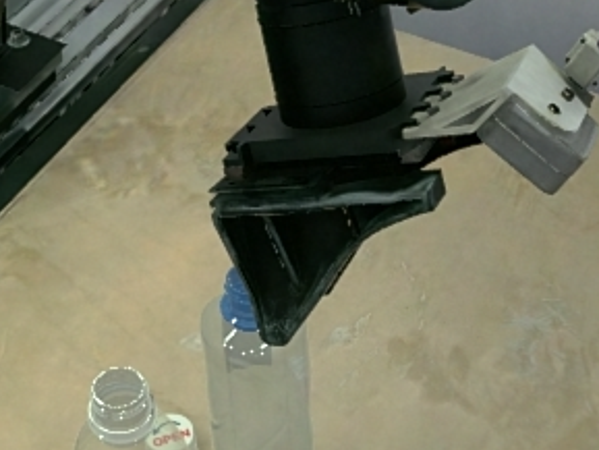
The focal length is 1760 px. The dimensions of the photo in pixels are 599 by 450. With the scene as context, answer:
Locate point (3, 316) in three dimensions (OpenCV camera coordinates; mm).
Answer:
(-189, 58, 1121)

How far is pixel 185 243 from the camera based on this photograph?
1.163 metres

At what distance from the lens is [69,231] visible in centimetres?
117.5

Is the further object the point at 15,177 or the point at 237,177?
the point at 15,177

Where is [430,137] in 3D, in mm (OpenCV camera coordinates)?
(55, -37, 748)

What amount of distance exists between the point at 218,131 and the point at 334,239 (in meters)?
0.483

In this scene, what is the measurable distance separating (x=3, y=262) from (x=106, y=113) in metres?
0.160

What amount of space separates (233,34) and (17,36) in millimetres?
164

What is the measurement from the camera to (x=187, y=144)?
4.050 ft

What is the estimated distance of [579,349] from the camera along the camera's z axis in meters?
1.087

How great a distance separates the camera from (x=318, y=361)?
108.6 centimetres

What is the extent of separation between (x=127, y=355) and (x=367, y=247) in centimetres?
17.6

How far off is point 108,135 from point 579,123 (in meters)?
0.576

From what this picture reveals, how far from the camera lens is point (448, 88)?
0.776m

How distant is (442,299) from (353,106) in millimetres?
389

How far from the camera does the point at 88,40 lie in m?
1.323

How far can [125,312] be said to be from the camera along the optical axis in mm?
1120

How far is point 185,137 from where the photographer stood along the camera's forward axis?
1.239 m

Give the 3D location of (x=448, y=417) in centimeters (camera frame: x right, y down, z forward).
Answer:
(8.8, 11.3, 105.2)
